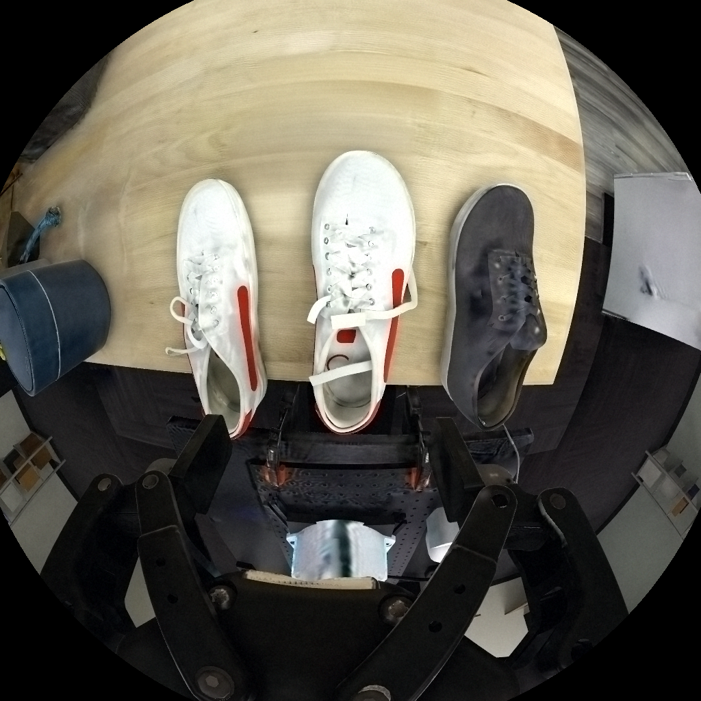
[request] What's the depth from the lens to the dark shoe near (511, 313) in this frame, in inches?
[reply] 7.0 in
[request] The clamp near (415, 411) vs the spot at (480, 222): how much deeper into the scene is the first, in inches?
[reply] 7.3 in
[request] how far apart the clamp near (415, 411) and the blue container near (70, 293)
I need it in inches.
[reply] 19.0 in
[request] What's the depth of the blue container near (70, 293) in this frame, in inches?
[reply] 6.8 in
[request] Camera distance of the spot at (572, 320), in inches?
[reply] 44.0 in
